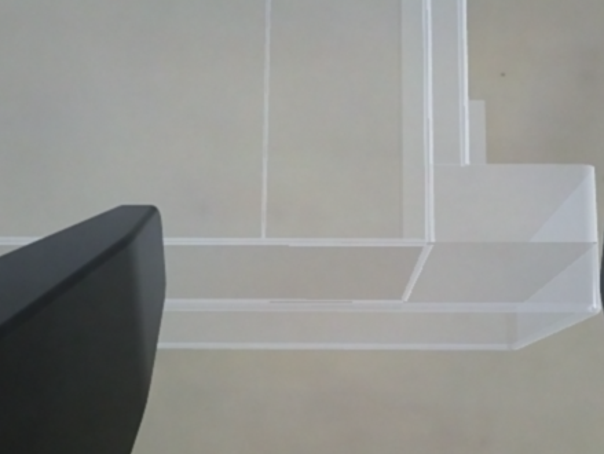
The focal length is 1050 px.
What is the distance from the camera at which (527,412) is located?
1.130 feet

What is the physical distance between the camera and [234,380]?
0.351 metres

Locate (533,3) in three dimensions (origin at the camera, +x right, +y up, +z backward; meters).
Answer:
(0.083, 0.080, -0.373)

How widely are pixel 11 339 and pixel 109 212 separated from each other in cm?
3.5

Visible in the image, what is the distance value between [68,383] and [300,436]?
0.886 ft

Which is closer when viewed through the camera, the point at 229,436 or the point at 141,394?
the point at 141,394

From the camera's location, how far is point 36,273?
84mm

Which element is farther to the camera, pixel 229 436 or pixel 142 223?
pixel 229 436

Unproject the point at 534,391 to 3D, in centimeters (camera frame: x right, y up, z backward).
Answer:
(7.7, -5.5, -34.6)

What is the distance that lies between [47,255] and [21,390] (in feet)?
0.059

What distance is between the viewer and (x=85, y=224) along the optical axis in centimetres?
10.1

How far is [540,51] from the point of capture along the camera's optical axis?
0.369 meters

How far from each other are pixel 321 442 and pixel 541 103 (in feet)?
0.458

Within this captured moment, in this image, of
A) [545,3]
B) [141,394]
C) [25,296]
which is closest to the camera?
[25,296]

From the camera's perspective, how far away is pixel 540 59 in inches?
14.52

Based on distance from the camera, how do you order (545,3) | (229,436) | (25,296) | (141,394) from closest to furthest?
(25,296)
(141,394)
(229,436)
(545,3)

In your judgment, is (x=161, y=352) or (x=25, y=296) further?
(x=161, y=352)

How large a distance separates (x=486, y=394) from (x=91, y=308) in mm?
275

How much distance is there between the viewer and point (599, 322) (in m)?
0.349

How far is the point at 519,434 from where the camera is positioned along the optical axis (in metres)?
0.343

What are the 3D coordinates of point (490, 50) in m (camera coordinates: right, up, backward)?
(0.067, 0.063, -0.370)

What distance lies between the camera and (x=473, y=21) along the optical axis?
1.223 feet
